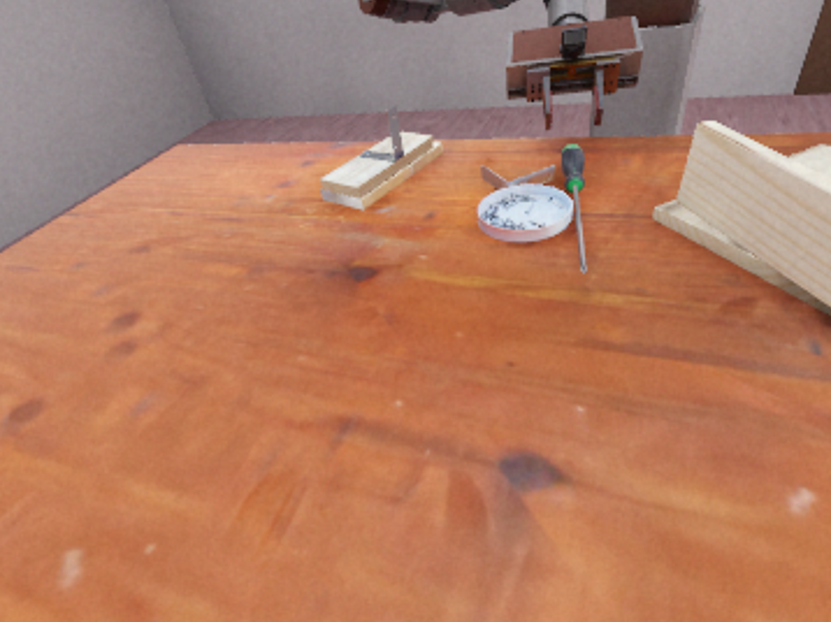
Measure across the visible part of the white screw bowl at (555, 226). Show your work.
Physical size ≈ 9.5 cm
Edges: (478, 213), (570, 213)
Size in the image = 570 − 478 = 92 px
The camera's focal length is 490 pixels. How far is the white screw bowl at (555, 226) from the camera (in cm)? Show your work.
Depth = focal length × physical size / size in the image = 490 × 9.5 / 92 = 50.6 cm
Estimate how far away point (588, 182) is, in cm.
55.0
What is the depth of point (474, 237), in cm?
50.5
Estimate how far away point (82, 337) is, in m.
0.492
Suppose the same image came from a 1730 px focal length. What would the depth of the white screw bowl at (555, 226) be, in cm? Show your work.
Depth = focal length × physical size / size in the image = 1730 × 9.5 / 92 = 178.6 cm
